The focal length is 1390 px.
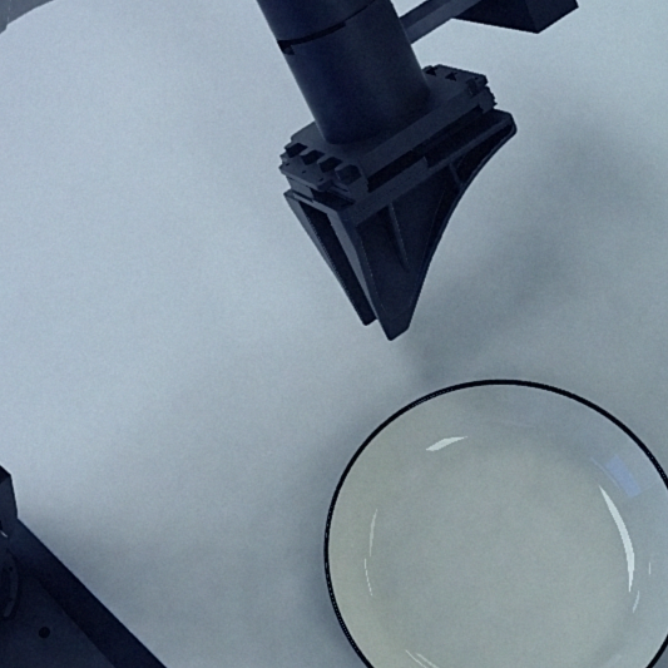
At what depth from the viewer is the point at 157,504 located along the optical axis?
0.750m

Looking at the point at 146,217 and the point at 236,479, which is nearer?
the point at 236,479

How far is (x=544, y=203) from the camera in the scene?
809 millimetres

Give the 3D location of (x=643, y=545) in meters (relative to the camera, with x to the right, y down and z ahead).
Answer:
(0.158, 0.108, 0.709)

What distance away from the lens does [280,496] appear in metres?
0.747

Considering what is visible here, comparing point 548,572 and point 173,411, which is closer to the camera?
point 548,572

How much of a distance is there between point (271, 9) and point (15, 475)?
0.974ft

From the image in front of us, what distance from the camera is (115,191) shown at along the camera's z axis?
831 mm

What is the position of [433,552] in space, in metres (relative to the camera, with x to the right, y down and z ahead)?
(0.051, 0.113, 0.720)

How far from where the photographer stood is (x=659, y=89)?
836 mm

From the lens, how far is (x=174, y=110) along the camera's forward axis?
2.792ft

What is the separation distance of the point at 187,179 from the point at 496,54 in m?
0.204

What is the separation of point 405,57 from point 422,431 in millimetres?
200

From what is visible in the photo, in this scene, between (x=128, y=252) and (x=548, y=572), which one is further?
(x=128, y=252)

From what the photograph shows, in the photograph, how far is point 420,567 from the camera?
2.353 ft

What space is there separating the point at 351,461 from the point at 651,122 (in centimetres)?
28.4

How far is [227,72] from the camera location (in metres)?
0.860
